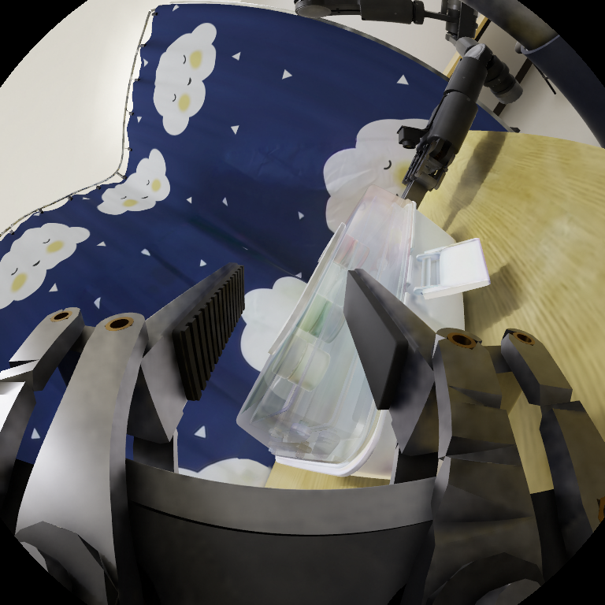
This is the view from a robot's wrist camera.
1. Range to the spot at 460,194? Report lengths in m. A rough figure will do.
0.28 m.
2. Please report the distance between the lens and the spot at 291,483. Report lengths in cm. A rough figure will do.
29 cm.
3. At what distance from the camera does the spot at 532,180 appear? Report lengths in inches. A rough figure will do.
6 in.
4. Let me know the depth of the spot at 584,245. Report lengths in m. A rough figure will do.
0.08 m.
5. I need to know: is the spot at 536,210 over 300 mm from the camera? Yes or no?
No.
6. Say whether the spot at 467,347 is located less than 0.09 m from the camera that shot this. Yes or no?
Yes.
